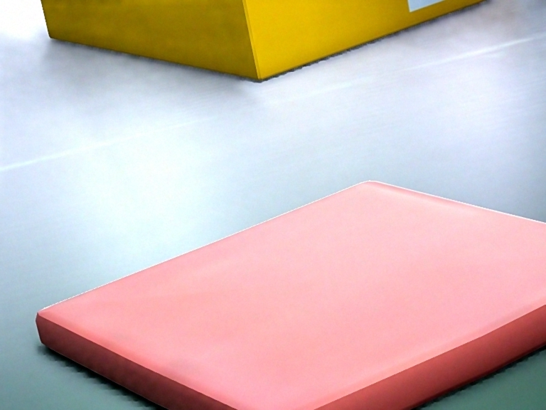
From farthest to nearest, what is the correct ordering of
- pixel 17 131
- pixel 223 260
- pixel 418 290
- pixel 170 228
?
pixel 17 131, pixel 170 228, pixel 223 260, pixel 418 290

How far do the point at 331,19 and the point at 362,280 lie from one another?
30.8 centimetres

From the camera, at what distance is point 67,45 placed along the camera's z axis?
933 millimetres

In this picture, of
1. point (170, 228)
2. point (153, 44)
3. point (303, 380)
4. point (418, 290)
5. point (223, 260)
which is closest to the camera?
point (303, 380)

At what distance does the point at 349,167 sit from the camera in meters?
0.651

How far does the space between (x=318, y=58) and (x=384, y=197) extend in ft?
0.775

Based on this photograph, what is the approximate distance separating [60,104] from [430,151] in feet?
0.742

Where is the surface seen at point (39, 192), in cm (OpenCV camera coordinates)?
(-8.7, -0.5, 69.6)

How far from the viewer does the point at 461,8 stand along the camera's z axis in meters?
0.840

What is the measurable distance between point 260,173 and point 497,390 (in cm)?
22.4

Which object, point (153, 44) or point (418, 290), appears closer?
point (418, 290)

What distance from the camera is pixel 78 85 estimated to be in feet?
2.779

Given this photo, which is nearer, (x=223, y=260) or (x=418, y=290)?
(x=418, y=290)

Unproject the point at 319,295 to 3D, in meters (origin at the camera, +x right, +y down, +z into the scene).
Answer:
(0.013, 0.024, 0.506)

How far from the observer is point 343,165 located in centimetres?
65.5

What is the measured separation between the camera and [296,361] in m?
0.466

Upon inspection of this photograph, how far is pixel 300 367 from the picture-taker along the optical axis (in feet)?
1.515

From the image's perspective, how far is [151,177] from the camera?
68.7 centimetres

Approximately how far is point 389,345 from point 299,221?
110mm

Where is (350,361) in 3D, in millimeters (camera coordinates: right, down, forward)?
(19, 38, 460)

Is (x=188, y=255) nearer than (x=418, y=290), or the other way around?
(x=418, y=290)

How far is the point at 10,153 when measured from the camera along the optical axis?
2.487 ft

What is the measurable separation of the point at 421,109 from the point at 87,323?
222 millimetres
